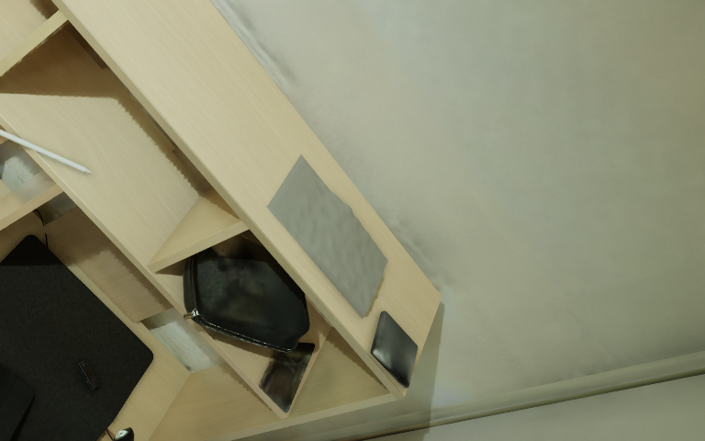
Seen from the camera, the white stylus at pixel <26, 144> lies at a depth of 4.4 feet.
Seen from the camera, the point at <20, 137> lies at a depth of 4.4 feet.
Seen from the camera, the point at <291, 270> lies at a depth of 4.3 feet.
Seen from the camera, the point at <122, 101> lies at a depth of 5.0 feet.
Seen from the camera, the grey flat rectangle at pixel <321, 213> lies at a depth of 4.6 feet.
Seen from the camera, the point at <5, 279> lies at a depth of 5.7 feet.
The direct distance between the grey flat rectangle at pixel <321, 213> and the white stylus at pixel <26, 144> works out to 1.6 feet.
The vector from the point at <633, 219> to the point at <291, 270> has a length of 1.9 feet.
